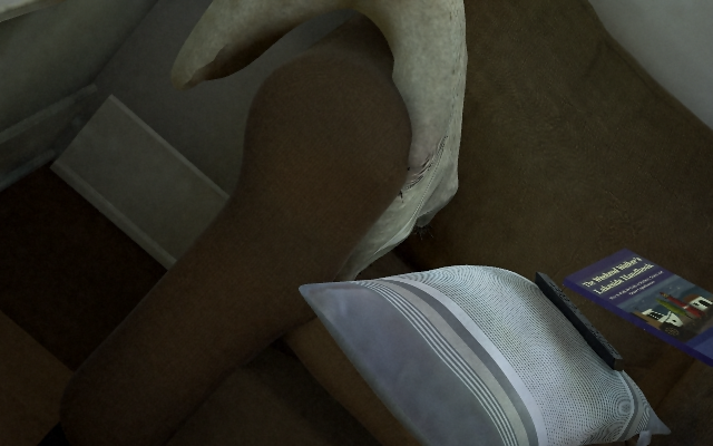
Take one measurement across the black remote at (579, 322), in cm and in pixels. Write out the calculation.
Real size: about 18.2 cm
Endpoints: (536, 274), (622, 370)
Size in pixels = sqrt((622 - 536)^2 + (370 - 274)^2) = 129 px
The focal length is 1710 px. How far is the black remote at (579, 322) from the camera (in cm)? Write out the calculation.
Depth = focal length * real size / size in pixels = 1710 * 18.2 / 129 = 241.3 cm
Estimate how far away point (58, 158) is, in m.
3.152
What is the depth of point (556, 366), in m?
2.224
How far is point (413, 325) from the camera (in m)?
2.089
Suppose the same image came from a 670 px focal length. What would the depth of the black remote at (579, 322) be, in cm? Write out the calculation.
Depth = focal length * real size / size in pixels = 670 * 18.2 / 129 = 94.5 cm
